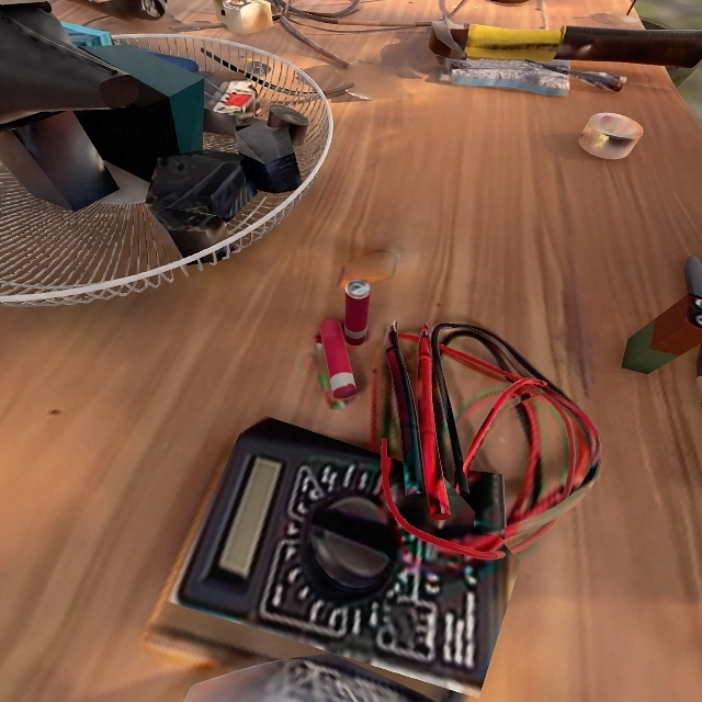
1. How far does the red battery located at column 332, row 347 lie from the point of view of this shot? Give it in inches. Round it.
It's 8 inches away.
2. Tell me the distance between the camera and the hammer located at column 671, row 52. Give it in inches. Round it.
Estimated at 16 inches.
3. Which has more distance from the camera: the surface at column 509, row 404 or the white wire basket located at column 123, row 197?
The white wire basket located at column 123, row 197, I'd say.
